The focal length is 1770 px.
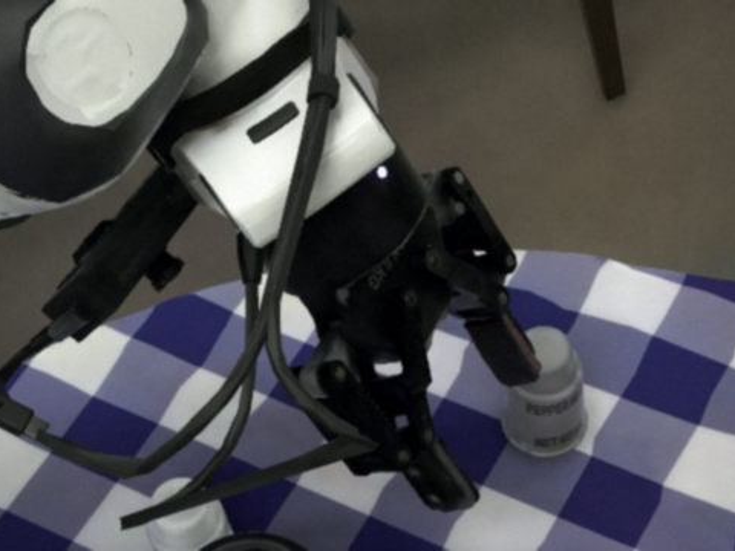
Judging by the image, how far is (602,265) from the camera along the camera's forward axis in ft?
3.280

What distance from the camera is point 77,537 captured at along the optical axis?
924 millimetres

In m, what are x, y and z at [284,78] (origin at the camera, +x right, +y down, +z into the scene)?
(-0.031, -0.073, 0.658)

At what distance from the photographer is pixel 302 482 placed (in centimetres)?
93.2

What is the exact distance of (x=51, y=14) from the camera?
579 mm

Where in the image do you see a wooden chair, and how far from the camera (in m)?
[593,20], 1.943 m

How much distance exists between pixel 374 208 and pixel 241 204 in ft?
0.266

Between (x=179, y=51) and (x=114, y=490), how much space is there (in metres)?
0.387

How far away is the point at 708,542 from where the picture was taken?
2.921ft

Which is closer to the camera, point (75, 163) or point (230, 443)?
point (75, 163)

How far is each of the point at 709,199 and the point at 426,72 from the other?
0.381 meters

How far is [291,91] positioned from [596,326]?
0.367m

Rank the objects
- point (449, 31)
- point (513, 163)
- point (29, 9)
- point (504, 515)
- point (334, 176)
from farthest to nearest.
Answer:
point (449, 31) > point (513, 163) > point (504, 515) > point (334, 176) > point (29, 9)

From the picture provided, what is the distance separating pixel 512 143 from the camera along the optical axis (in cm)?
204.3

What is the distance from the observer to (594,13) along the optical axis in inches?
76.13

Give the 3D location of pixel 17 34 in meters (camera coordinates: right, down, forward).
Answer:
(-0.113, -0.078, 0.571)

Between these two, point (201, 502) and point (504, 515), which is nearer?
point (201, 502)

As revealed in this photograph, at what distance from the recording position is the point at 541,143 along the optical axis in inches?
80.27
